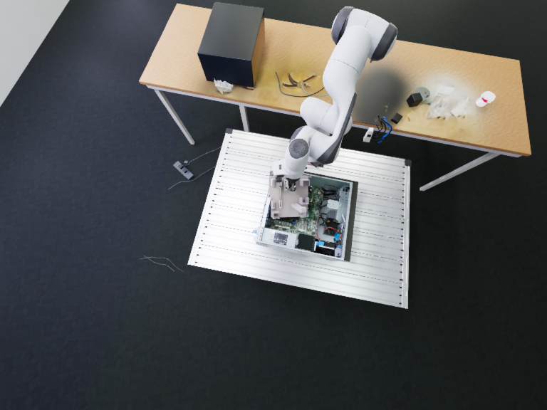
What depth does the camera see the open grey computer case at (327,246) at? Give it in feet. Roughly is fine. Reply in plain English.
=> Looks like 3 feet.
What depth does the camera see the surface at (318,275) at? Give it in feet. Roughly is fine. Reply in plain English.
=> Looks like 4 feet.
What depth does the camera see the surface at (246,327) at? Give it in feet. Roughly is fine. Reply in plain English.
=> Looks like 6 feet.
What depth does the camera see the surface at (451,325) at? Give it in feet. Roughly is fine. Reply in plain English.
=> Looks like 6 feet.
What depth does the camera see the surface at (345,163) at? Give it in feet. Roughly is fine. Reply in plain English.
=> Looks like 4 feet.
